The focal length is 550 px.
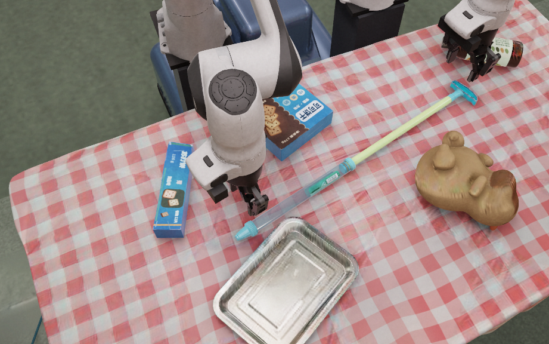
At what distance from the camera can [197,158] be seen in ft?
2.960

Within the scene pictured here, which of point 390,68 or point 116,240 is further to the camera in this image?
point 390,68

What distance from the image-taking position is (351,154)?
4.105ft

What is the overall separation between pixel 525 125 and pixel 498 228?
0.290 m

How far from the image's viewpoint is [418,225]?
45.73 inches

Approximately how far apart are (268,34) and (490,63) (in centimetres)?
53.5

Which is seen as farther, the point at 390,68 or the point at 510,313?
the point at 390,68

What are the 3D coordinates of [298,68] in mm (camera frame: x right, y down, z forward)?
(38, -164, 877)

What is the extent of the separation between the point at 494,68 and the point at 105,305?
1.057m

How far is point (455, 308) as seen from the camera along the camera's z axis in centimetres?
107.3

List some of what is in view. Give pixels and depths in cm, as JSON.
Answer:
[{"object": "blue cookie pack", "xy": [166, 210], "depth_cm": 113.8}, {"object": "yellow green rod", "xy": [248, 229], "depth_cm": 113.1}, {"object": "brown plush toy", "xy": [452, 162], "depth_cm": 107.8}, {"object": "silver metal tray", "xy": [334, 271], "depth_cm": 111.0}]

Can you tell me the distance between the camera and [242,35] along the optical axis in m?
1.433

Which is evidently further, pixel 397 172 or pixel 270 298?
pixel 397 172

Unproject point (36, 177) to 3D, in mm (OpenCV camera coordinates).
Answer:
(-522, 11, 1234)

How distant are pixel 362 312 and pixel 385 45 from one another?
0.698 metres

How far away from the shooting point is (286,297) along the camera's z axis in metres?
1.086

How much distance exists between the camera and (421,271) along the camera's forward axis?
43.75 inches

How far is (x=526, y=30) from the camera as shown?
1.438 meters
